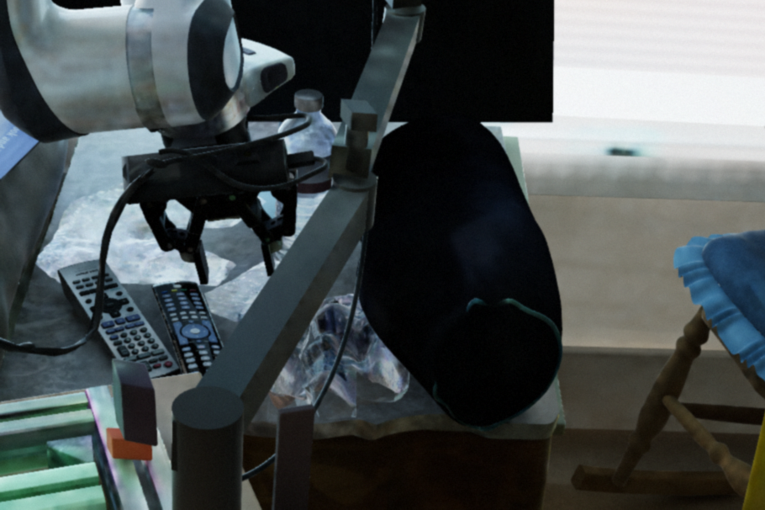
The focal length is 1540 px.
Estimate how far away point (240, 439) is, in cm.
69.2
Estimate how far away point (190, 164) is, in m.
1.248
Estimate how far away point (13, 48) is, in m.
1.137
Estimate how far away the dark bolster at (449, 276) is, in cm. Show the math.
Actual size ≈ 18.5 cm
Edges: (365, 315), (542, 233)
Size in the image = √((542 - 365)² + (315 - 233)²) = 195 px
Depth = focal length × actual size / size in the image = 1540 × 18.5 / 195 = 146.1 cm
